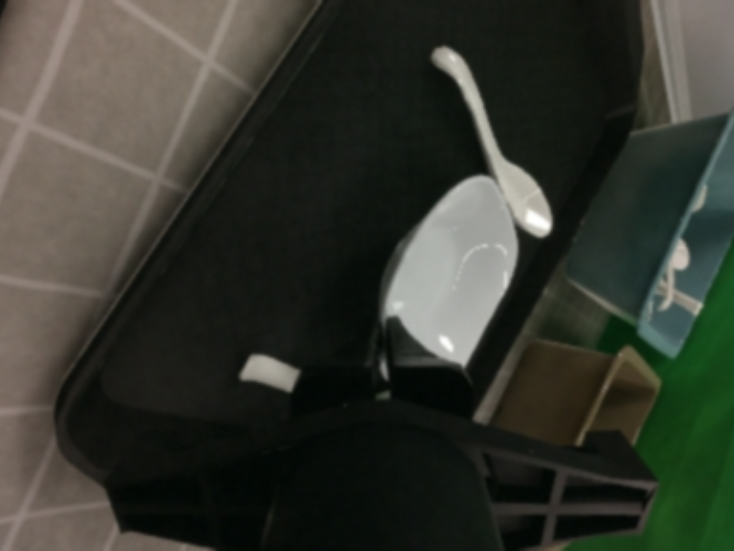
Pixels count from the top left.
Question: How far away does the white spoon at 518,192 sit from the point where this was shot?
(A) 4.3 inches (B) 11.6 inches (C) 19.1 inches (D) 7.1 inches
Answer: B

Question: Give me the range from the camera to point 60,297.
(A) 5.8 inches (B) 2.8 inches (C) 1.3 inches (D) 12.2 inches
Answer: A

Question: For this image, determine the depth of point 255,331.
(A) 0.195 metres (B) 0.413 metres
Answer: A

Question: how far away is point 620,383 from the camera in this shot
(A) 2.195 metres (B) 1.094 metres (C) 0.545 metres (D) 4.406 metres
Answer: C

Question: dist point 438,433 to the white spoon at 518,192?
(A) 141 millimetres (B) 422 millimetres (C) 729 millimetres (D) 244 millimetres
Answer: D

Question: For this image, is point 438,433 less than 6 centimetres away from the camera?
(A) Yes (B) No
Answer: B

